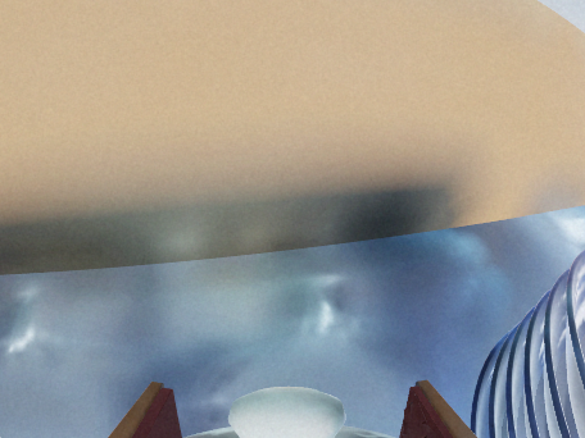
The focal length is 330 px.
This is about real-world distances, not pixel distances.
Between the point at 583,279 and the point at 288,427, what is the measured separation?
151 mm

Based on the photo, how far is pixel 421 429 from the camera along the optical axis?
6.4 centimetres

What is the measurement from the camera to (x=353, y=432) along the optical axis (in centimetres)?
10.7

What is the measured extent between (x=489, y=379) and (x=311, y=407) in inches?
5.41

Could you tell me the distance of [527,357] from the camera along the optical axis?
10.4 cm

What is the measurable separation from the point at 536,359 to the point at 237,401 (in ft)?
0.486

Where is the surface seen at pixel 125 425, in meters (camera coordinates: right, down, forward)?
(-0.036, 0.045, 0.054)

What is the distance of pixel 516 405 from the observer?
12.4cm

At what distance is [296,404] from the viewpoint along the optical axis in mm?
83

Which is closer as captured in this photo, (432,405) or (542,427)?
(432,405)

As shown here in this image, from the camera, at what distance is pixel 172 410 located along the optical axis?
7.1 cm

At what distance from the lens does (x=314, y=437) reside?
0.245 ft

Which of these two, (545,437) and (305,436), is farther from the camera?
(545,437)

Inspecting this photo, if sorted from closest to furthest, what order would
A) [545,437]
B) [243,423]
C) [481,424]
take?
[243,423], [545,437], [481,424]

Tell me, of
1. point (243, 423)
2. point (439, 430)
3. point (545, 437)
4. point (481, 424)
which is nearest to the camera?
point (439, 430)

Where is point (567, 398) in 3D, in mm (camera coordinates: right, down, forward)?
(144, 94, 108)

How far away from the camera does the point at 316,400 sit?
0.087 m

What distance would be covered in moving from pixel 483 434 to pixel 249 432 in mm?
154

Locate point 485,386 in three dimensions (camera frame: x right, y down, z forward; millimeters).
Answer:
(111, 95, 146)

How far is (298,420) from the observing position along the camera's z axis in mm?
76

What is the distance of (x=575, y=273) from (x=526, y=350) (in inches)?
1.59

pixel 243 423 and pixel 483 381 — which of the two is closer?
pixel 243 423

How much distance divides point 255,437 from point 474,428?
0.388 feet
